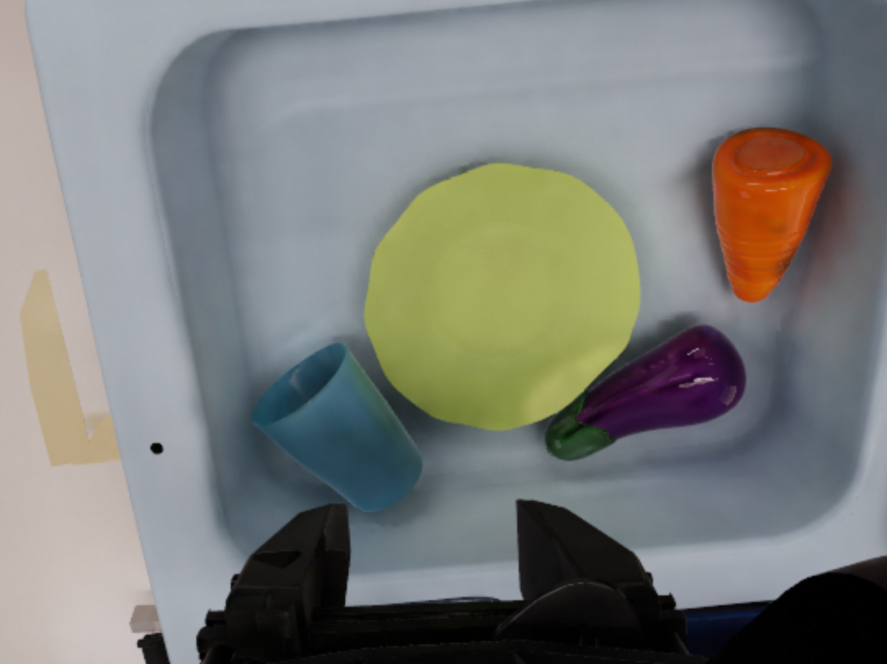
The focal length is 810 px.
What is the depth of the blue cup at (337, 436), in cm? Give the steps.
True span ≈ 5.5 cm
Opposite edges: (289, 371), (388, 506)
Span in pixels = √((388 − 289)² + (506 − 371)²) = 167 px
Depth = focal length × true span ÷ span in pixels = 810 × 5.5 ÷ 167 = 26.7 cm
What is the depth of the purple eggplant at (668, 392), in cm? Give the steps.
True span ≈ 6.5 cm
Opposite edges: (558, 459), (737, 351)
Span in pixels = √((737 − 558)² + (459 − 351)²) = 209 px
Depth = focal length × true span ÷ span in pixels = 810 × 6.5 ÷ 209 = 25.2 cm
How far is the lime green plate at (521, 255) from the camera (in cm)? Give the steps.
True span ≈ 8.7 cm
Opposite edges: (400, 392), (598, 194)
Span in pixels = √((598 − 400)² + (392 − 194)²) = 280 px
Depth = focal length × true span ÷ span in pixels = 810 × 8.7 ÷ 280 = 25.2 cm
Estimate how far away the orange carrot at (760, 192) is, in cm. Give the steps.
True span ≈ 4.4 cm
Opposite edges: (728, 274), (785, 129)
Span in pixels = √((785 − 728)² + (274 − 129)²) = 156 px
Depth = focal length × true span ÷ span in pixels = 810 × 4.4 ÷ 156 = 22.8 cm
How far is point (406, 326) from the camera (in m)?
0.261
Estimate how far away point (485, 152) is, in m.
0.246
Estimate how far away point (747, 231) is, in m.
0.228
